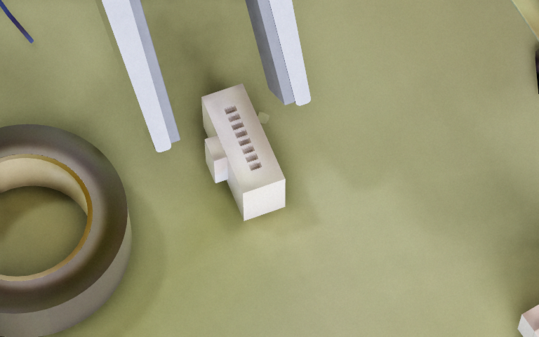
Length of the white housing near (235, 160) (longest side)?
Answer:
3.7 centimetres
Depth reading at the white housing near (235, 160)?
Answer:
49.8 centimetres
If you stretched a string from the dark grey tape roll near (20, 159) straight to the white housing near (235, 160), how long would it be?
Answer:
6.1 centimetres
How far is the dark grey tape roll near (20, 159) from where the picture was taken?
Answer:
49.9 centimetres
